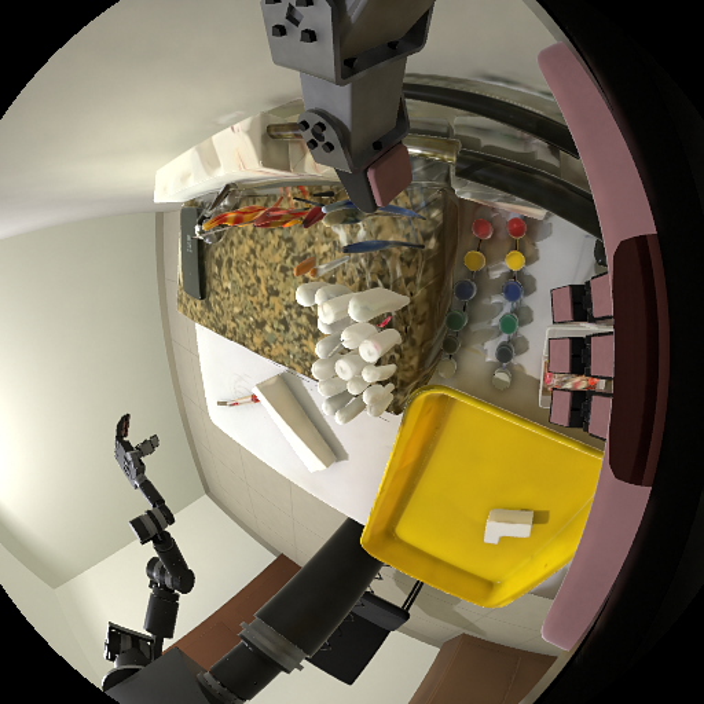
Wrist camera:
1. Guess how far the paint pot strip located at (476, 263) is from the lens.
0.238 m
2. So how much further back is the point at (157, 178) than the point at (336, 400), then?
0.087 m
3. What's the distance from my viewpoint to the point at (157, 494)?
0.661 m
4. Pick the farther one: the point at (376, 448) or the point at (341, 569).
the point at (341, 569)
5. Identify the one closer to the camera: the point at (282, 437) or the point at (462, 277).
the point at (462, 277)
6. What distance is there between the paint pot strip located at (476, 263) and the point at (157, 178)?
0.510 m
